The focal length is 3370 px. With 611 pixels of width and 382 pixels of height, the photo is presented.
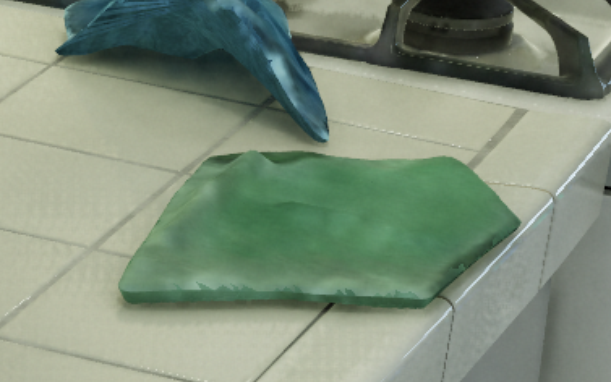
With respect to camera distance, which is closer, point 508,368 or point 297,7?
point 508,368

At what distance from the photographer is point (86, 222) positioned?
4.841ft

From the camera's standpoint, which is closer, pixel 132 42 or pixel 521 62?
pixel 132 42

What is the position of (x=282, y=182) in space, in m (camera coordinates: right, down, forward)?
(-0.010, -0.004, 1.517)

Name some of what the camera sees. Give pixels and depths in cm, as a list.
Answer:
- green cloth [380,238]: 146.1 cm
- blue towel [164,4]: 165.8 cm

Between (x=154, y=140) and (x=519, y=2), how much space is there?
288mm

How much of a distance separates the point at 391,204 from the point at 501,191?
0.080 metres

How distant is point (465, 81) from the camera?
5.730ft

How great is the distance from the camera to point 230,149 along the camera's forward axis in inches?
62.34

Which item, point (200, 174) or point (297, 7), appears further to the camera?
point (297, 7)

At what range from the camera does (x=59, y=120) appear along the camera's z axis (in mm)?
1598

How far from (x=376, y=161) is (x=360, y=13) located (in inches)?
15.04

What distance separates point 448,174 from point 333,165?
5.3cm

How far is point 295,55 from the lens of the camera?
1.666 metres

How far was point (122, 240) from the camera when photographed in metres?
1.460

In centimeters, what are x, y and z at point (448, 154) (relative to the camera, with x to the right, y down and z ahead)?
(6.8, -1.7, 160.7)

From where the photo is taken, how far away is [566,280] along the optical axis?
5.609ft

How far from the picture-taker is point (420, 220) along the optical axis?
1.488 metres
